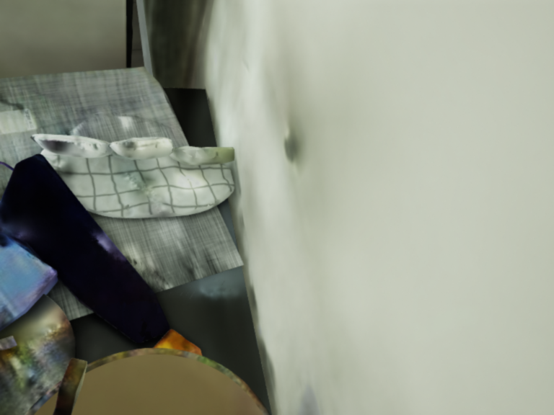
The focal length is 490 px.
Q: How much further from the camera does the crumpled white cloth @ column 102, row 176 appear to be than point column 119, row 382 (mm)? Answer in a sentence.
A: It's 250 millimeters farther away.
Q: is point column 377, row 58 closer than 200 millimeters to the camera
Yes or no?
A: no
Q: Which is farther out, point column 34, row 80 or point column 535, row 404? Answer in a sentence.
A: Point column 34, row 80 is further away.
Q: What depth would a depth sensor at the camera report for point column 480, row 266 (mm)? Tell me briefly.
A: 315 millimeters.
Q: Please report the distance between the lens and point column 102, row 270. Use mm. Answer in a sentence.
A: I'd say 712 millimeters.
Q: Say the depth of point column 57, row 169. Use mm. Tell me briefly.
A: 773 millimeters, roughly.
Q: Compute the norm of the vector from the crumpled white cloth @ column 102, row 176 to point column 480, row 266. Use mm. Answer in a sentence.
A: That's roughly 635 millimeters.
